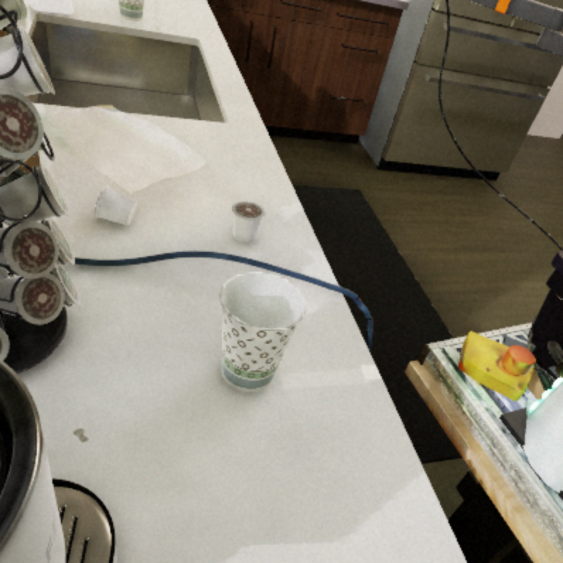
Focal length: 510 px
**Question:** Camera-to-black coffee pod carousel at pixel (19, 40) range? Report lengths in centimeters.
**Answer:** 37.5 cm

**Question:** i need the depth for the spot at (77, 560)
Report lengths in centimeters.
**Answer:** 36.9 cm

**Question:** Let me check the distance from the dark blue cable at pixel (365, 311) to the black coffee pod carousel at pixel (19, 40). Report lengths in centimeters.
**Answer:** 52.1 cm

**Question:** From the camera, how far is the paper towel sheet at pixel (108, 152)? Report lengths in centimeters.
**Answer:** 90.9 cm

**Question:** What is the depth value of the spot at (214, 108)? Report lengths in centimeters.
**Answer:** 128.4 cm

**Question:** Is the dark blue cable at pixel (365, 311) nearer than 46 cm to the camera or not?
**Answer:** no

